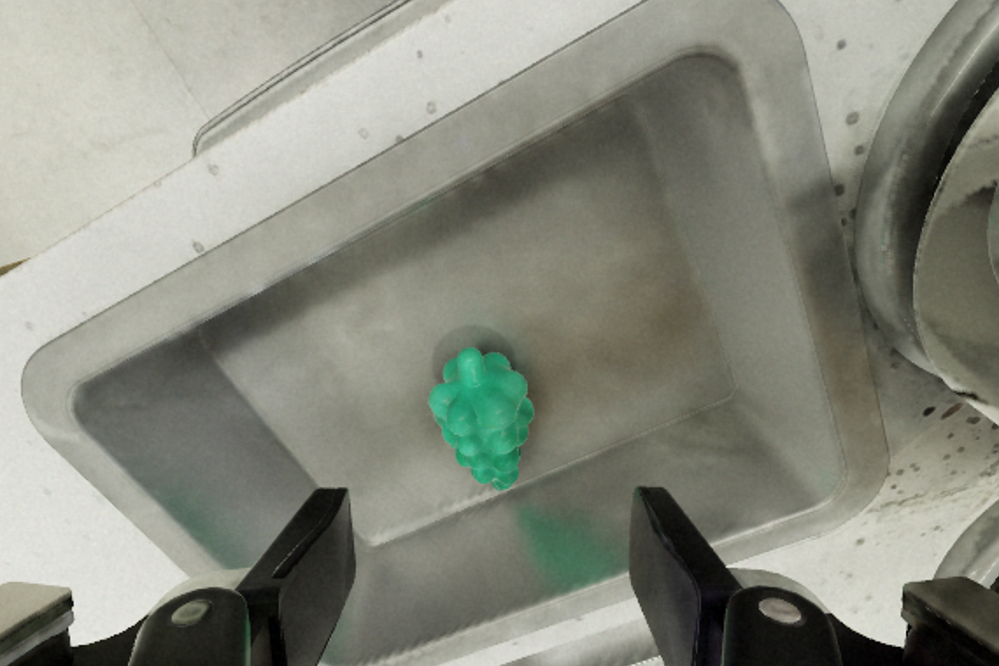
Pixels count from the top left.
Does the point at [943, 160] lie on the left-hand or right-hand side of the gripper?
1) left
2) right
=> 2)
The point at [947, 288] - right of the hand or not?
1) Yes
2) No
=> 1)
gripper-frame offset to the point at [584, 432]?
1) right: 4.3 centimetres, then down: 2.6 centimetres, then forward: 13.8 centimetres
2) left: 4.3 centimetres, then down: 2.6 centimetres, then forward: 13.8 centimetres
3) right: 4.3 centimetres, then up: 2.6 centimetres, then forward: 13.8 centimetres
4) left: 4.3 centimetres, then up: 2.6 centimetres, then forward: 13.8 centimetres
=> 1)
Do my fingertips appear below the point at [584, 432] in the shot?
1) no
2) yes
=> 2)
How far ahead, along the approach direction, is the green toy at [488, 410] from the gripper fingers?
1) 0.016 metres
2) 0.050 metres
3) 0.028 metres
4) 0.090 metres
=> 4)
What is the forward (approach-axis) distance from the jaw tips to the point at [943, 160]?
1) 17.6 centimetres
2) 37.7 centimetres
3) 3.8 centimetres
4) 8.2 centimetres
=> 3)
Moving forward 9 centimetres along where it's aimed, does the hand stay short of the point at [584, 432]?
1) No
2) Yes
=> 2)
